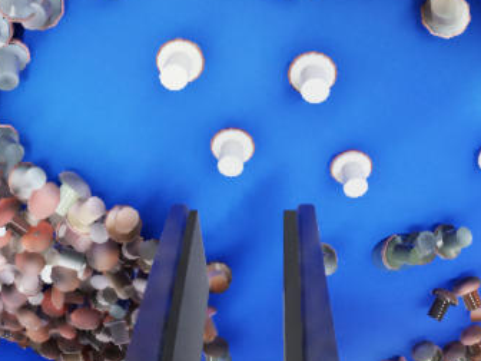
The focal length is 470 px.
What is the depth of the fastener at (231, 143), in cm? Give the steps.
Physical span ≈ 1.3 cm
Opposite edges: (225, 127), (242, 170)
Span in pixels = sqrt((242 - 225)^2 + (170 - 127)^2) = 46 px
Distance = focal length * physical span / span in pixels = 470 * 1.3 / 46 = 13.3 cm
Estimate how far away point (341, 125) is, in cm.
13.1
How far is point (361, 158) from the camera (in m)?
0.133
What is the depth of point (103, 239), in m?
0.142
